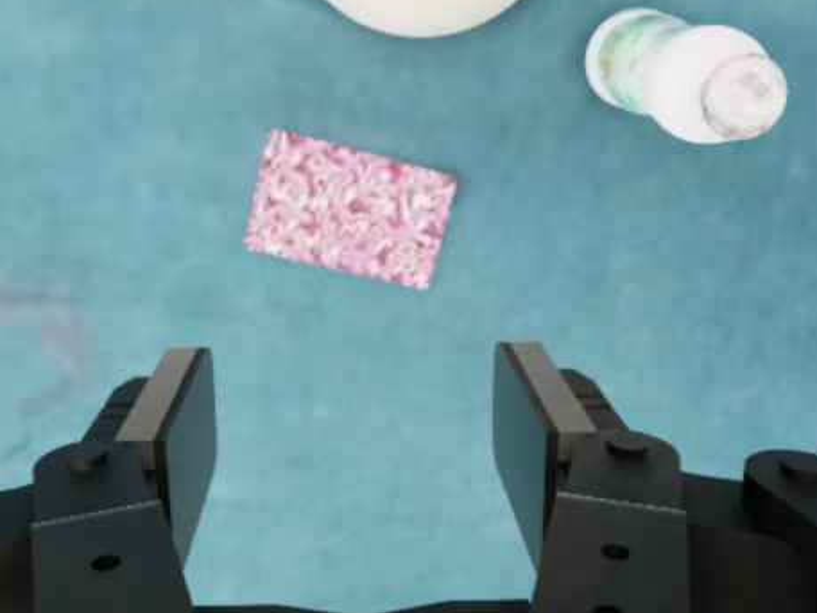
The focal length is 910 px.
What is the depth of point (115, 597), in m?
0.074
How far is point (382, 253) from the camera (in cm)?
40.9
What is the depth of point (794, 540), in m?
0.096
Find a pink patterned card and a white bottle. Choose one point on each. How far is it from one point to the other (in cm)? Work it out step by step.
Pink patterned card: pixel (334, 181), depth ≈ 39.8 cm
White bottle: pixel (645, 47), depth ≈ 32.8 cm
Offset across the image ≈ 12.2 cm
Depth offset = 39.8 - 32.8 = 7.0 cm
Distance = √(offset across the image² + depth offset²) = √(12.2² + 7.0²) = 14.1 cm
